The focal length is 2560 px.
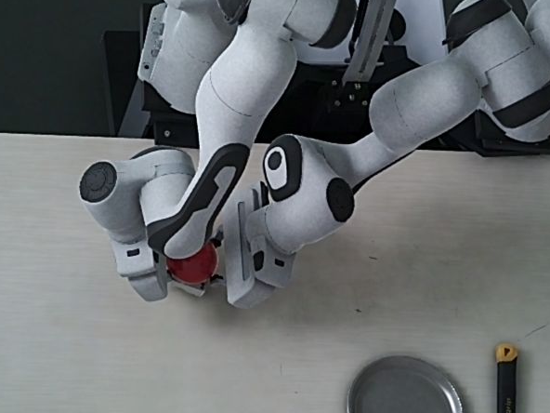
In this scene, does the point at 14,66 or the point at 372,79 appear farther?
the point at 14,66

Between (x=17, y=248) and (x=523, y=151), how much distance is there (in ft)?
3.053

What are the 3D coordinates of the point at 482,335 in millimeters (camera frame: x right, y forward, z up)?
(352, 4347, -218)

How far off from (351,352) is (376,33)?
537 mm

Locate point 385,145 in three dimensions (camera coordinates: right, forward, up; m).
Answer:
(0.172, 4.007, 0.095)

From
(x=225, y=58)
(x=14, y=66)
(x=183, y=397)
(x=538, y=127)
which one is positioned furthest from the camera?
(x=14, y=66)

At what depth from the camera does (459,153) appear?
14.817 feet

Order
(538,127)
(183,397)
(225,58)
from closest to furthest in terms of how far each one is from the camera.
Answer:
(225,58)
(183,397)
(538,127)

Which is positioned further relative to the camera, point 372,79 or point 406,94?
point 372,79

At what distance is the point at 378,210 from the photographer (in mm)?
4420

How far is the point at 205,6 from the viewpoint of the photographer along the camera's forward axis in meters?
4.073

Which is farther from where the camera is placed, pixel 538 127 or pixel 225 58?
pixel 538 127

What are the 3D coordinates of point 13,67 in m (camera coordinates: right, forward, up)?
(-0.539, 5.278, 0.286)

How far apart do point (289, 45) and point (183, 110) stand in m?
0.610

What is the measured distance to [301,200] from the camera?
13.355 feet

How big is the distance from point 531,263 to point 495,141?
0.228m

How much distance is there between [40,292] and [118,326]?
13.9cm

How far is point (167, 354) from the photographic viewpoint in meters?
4.192

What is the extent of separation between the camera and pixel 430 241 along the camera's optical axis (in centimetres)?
441.4

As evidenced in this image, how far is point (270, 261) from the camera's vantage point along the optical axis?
13.500ft

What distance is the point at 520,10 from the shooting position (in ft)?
18.547

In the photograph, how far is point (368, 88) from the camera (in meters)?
4.579

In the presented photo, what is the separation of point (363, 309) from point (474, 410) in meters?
0.252
